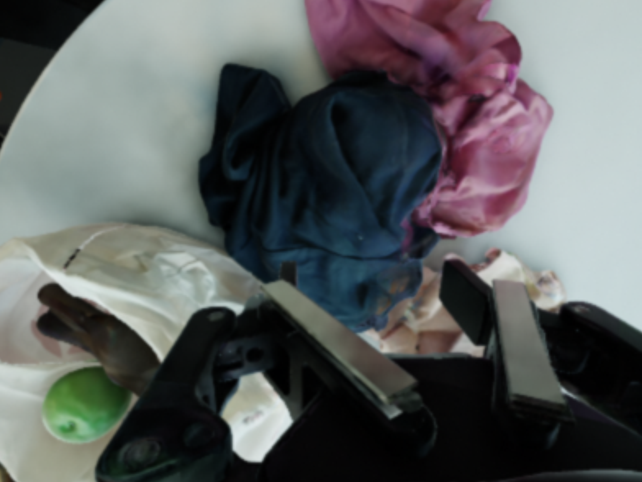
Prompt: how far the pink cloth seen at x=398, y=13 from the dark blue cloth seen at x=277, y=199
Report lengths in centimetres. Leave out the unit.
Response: 18.0

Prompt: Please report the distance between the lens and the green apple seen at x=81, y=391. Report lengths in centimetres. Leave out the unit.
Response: 33.9

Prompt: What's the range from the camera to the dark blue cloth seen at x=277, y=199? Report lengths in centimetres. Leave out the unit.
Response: 29.4

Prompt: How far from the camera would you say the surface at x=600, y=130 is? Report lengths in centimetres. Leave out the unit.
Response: 35.0

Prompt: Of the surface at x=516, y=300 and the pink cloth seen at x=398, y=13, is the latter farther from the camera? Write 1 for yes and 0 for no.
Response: 1

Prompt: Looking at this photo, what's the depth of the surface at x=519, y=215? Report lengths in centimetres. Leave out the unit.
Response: 37.4

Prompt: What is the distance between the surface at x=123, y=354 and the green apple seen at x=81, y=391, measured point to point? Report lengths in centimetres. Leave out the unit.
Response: 8.0

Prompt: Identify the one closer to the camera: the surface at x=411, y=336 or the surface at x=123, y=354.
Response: surface at x=123, y=354

